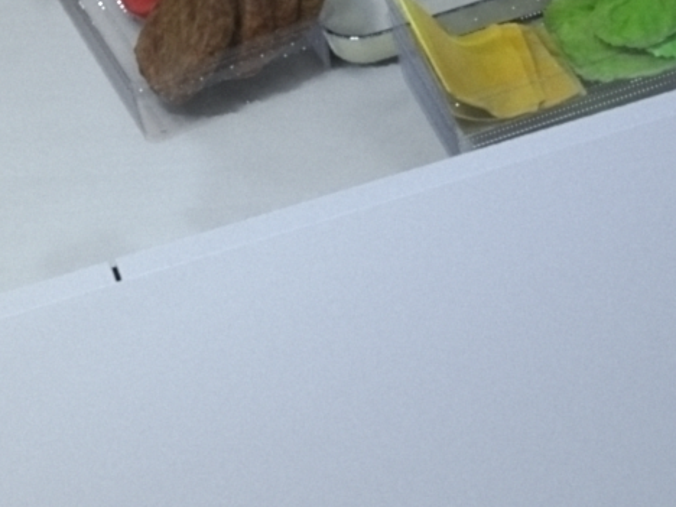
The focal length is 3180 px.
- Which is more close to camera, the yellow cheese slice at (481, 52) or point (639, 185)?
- Point (639, 185).
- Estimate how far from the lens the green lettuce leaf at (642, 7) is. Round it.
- 1.9 meters.
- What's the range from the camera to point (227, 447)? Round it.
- 1.2 meters.
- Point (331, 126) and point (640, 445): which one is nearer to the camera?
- Point (640, 445).
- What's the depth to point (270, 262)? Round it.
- 1.2 meters.
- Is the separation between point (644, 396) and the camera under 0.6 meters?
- No.
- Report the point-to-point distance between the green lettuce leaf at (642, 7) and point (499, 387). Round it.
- 0.8 meters.
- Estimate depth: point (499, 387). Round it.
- 1.2 meters.
